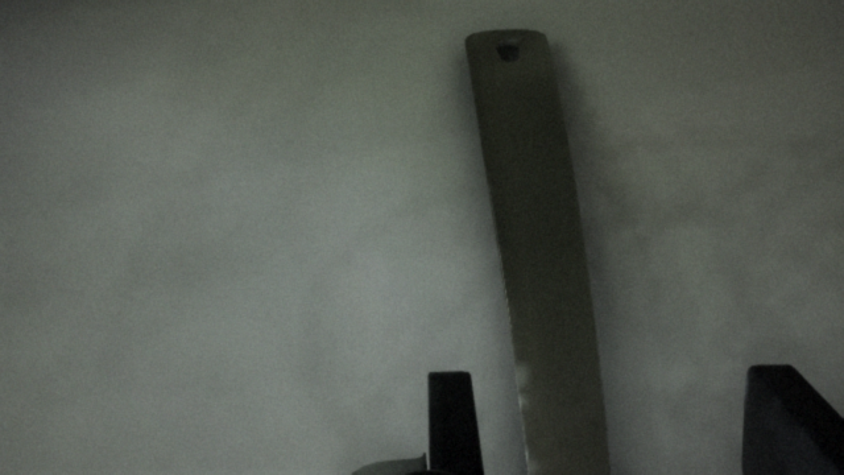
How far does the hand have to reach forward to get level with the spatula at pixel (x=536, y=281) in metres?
0.039 meters
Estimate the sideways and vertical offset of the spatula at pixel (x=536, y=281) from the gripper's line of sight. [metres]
Left 0.007 meters, then up 0.012 meters
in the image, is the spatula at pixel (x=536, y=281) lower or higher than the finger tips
Higher
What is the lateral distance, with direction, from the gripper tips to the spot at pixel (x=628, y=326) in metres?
Right 0.016 meters
